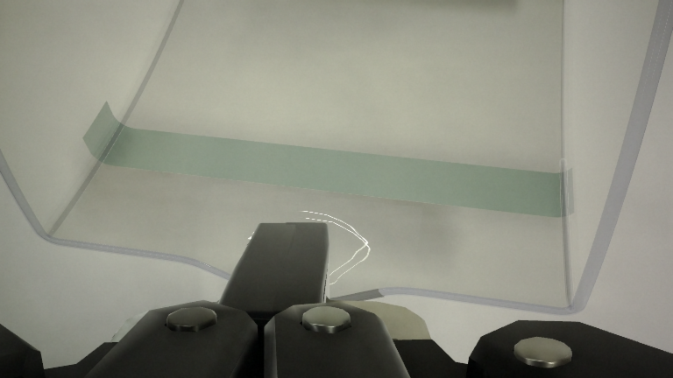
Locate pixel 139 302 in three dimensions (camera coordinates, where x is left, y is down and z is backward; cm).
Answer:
(5.5, 3.2, -19.2)

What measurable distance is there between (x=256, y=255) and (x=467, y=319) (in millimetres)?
103

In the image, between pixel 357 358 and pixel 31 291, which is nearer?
pixel 357 358

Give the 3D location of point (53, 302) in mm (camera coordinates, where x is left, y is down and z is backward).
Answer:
(80, 32, -196)

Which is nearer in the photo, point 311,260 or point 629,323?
point 311,260

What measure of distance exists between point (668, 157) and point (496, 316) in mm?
61

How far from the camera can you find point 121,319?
0.19 metres

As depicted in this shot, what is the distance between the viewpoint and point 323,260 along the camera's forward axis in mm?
88

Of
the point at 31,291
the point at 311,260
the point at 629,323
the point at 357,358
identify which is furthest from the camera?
the point at 31,291

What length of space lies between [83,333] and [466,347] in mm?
105

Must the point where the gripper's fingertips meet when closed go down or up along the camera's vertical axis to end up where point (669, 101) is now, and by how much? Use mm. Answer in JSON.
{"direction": "up", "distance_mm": 38}

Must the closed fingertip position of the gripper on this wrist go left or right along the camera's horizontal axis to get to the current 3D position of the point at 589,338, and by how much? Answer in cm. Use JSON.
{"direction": "right", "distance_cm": 2.9}

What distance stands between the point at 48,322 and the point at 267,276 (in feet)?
0.45

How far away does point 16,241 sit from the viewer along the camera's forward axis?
0.658 feet

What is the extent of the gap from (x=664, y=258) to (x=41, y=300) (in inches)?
6.65

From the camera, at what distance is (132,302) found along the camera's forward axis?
0.631 ft

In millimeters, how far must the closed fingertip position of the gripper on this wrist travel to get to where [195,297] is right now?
88

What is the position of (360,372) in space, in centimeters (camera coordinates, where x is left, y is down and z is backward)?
(-0.2, 1.4, -5.4)

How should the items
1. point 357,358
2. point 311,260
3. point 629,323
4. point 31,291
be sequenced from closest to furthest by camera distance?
point 357,358, point 311,260, point 629,323, point 31,291

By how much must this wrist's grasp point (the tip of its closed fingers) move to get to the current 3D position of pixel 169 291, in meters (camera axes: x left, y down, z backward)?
(0.039, 0.013, -0.082)

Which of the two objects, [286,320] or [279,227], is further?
[279,227]

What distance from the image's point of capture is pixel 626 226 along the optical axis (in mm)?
177

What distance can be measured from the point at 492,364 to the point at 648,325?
0.14 meters

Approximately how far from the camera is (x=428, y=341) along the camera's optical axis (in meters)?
0.07

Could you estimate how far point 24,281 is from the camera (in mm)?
198

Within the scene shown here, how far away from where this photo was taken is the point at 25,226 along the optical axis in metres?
0.20

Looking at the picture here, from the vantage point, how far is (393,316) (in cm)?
7.7
